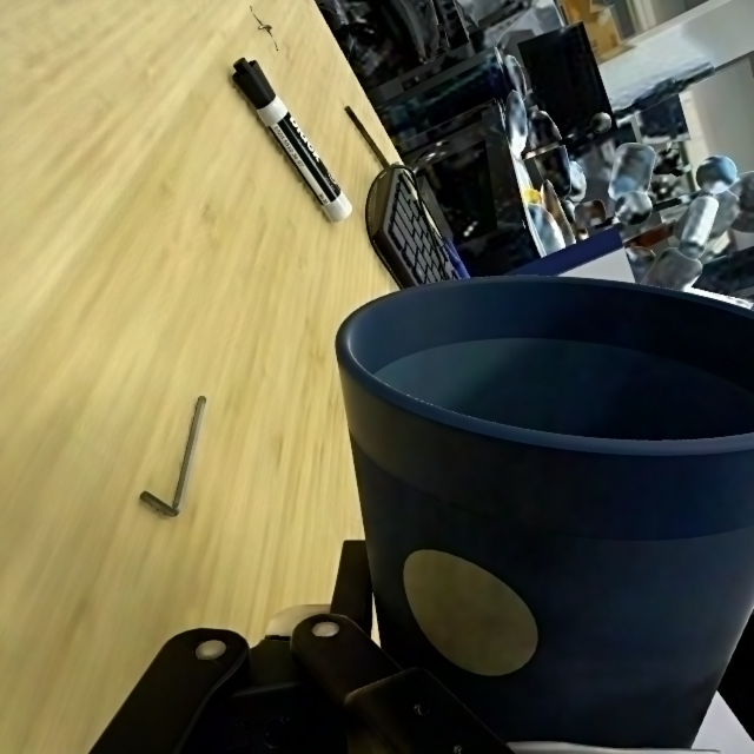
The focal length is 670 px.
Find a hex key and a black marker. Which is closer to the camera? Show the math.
Hex key: at (192, 436), depth ≈ 24.8 cm
Black marker: at (329, 202), depth ≈ 46.9 cm
Depths: 24.8 < 46.9
Closer: hex key
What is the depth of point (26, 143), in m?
0.229
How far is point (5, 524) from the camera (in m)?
0.171
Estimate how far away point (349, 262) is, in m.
0.491
